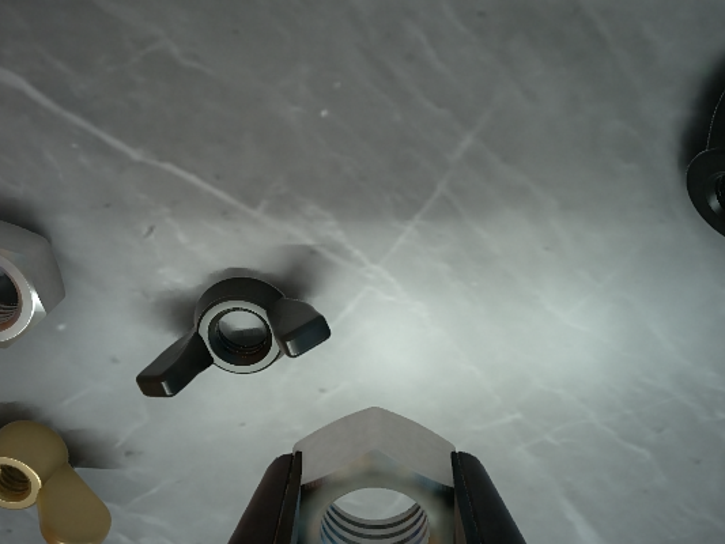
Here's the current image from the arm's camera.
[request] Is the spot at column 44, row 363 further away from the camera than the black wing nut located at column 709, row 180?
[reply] yep
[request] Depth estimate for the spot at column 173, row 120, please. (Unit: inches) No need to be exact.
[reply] roughly 5 in
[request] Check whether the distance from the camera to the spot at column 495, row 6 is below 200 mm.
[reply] yep
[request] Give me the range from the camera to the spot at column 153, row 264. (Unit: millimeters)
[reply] roughly 151 mm
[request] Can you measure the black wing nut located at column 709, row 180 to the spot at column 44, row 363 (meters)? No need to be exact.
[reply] roughly 0.15 m
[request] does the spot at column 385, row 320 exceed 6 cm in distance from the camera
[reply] yep
